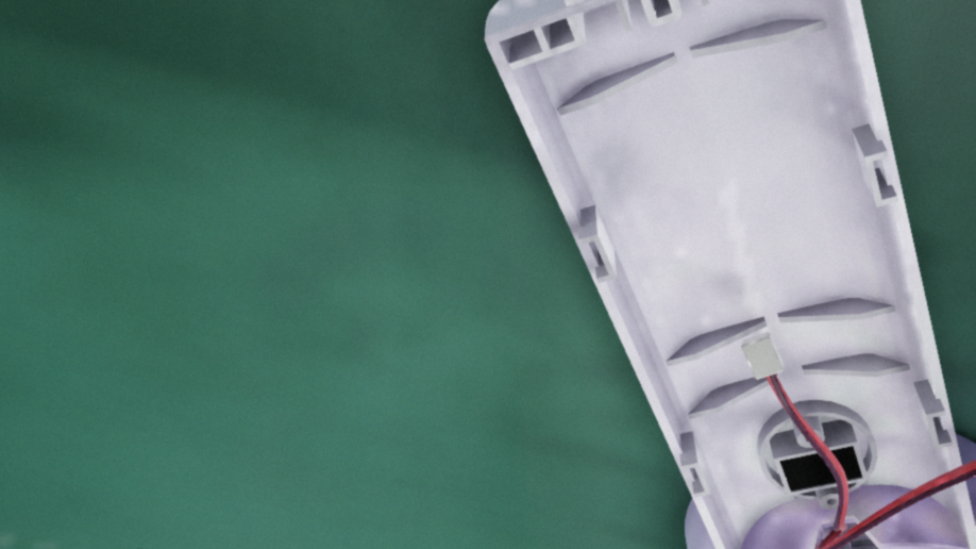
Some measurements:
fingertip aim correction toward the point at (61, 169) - Left: 2.8 inches, up: 0.8 inches
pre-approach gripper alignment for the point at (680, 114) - Right: 1.1 inches, up: 1.6 inches
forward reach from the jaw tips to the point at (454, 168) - 2.9 inches
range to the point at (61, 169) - 6.8 inches
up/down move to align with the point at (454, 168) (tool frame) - Up: 0.9 inches
